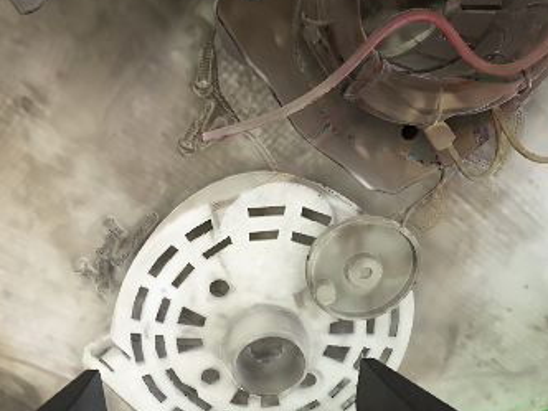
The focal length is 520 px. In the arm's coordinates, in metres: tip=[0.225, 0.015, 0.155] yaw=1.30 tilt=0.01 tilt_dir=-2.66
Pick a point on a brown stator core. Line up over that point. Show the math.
Brown stator core: pixel (434, 83)
Where the gripper would land: (222, 223)
Offset right in the picture ≈ 0.053 m
Offset up in the picture ≈ 0.056 m
Picture right, in the arm's axes = (cos(yaw), sin(yaw)) = (cos(1.30), sin(1.30)) = (0.267, 0.964)
Picture up, in the arm's axes = (-sin(yaw), cos(yaw)) = (-0.964, 0.267)
Move = offset right × picture right + offset up × picture up = 0.053 × (0.267, 0.964) + 0.056 × (-0.964, 0.267) = (-0.040, 0.066) m
Goal = tip + move = (0.225, 0.015) + (-0.040, 0.066) = (0.185, 0.081) m
Distance to move = √((-0.040)² + 0.066²) = 0.077 m
Already lined up (within 0.02 m)? 0.077 ≥ 0.02, so no
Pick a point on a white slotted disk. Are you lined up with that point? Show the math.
White slotted disk: pixel (271, 306)
Where the gripper would land: (222, 223)
Offset right in the picture ≈ 0.019 m
Offset up in the picture ≈ -0.036 m
Picture right, in the arm's axes = (cos(yaw), sin(yaw)) = (cos(1.30), sin(1.30)) = (0.267, 0.964)
Picture up, in the arm's axes = (-sin(yaw), cos(yaw)) = (-0.964, 0.267)
Move = offset right × picture right + offset up × picture up = 0.019 × (0.267, 0.964) + (-0.036) × (-0.964, 0.267) = (0.040, 0.009) m
Goal = tip + move = (0.225, 0.015) + (0.040, 0.009) = (0.265, 0.024) m
Distance to move = √(0.040² + 0.009²) = 0.041 m
Lined up (within 0.02 m)? 0.041 ≥ 0.02, so no
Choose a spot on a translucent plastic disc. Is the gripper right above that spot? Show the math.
Translucent plastic disc: pixel (354, 278)
Where the gripper would land: (222, 223)
Offset right in the picture ≈ 0.049 m
Offset up in the picture ≈ -0.021 m
Picture right, in the arm's axes = (cos(yaw), sin(yaw)) = (cos(1.30), sin(1.30)) = (0.267, 0.964)
Picture up, in the arm's axes = (-sin(yaw), cos(yaw)) = (-0.964, 0.267)
Move = offset right × picture right + offset up × picture up = 0.049 × (0.267, 0.964) + (-0.021) × (-0.964, 0.267) = (0.033, 0.042) m
Goal = tip + move = (0.225, 0.015) + (0.033, 0.042) = (0.258, 0.057) m
Distance to move = √(0.033² + 0.042²) = 0.053 m
Lined up (within 0.02 m)? 0.053 ≥ 0.02, so no
